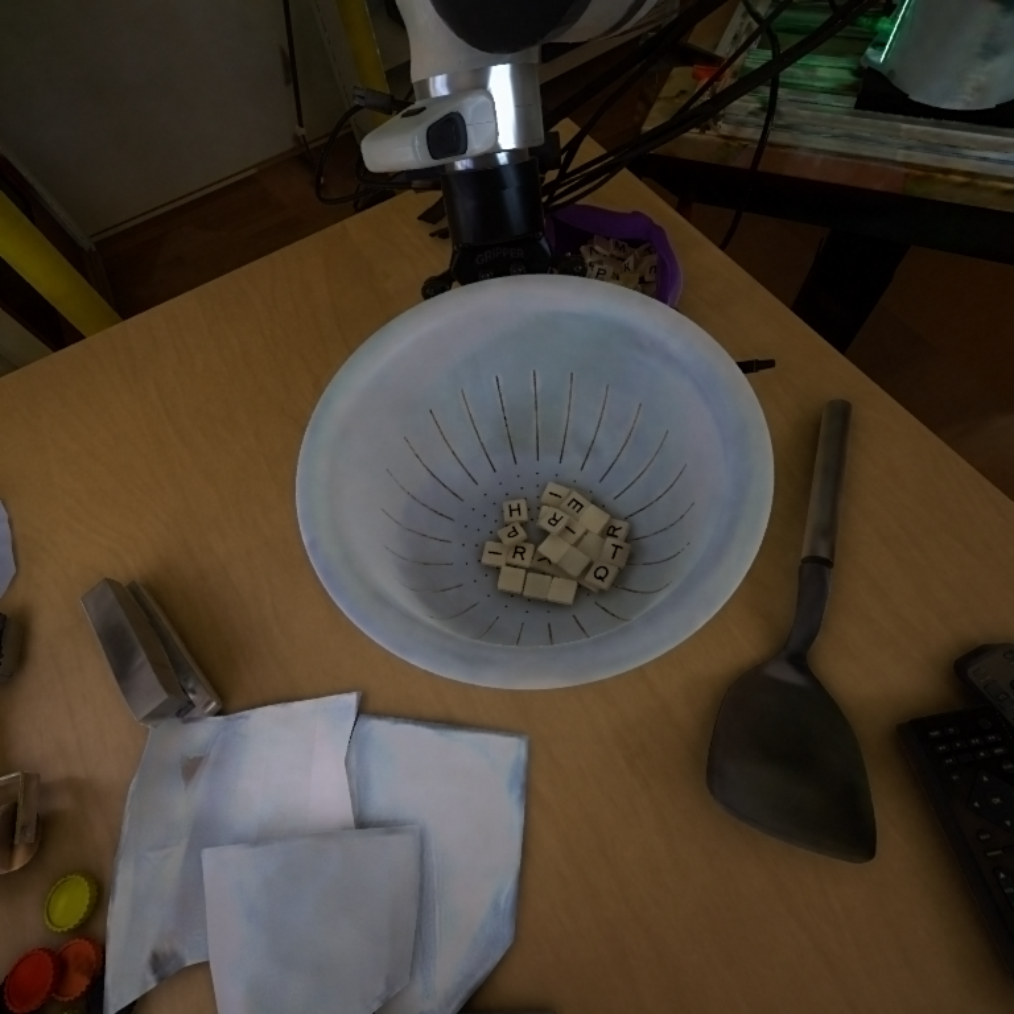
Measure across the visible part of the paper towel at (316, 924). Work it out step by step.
True span ≈ 12.2 cm
Edges: (207, 932), (417, 917)
Span in the image = √((417 - 207)² + (932 - 917)²) = 211 px
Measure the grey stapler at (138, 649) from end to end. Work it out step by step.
True span ≈ 12.6 cm
Edges: (96, 584), (182, 716)
Span in the image = √((182 - 96)² + (716 - 584)²) = 158 px
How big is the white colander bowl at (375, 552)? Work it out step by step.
True span ≈ 26.1 cm
Edges: (295, 481), (773, 481)
Span in the image = 773 - 295 = 478 px
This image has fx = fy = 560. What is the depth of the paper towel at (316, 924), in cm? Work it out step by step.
Distance from the camera = focal length × true span / span in the image = 560 × 12.2 / 211 = 32.4 cm
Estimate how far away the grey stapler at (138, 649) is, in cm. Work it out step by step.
Distance from the camera = focal length × true span / span in the image = 560 × 12.6 / 158 = 44.7 cm
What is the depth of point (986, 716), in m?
0.349
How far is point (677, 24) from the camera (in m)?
0.404
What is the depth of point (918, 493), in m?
0.445
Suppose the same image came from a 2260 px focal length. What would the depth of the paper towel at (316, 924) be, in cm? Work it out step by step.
Distance from the camera = focal length × true span / span in the image = 2260 × 12.2 / 211 = 130.7 cm
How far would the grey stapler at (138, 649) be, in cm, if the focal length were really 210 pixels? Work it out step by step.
Distance from the camera = focal length × true span / span in the image = 210 × 12.6 / 158 = 16.7 cm
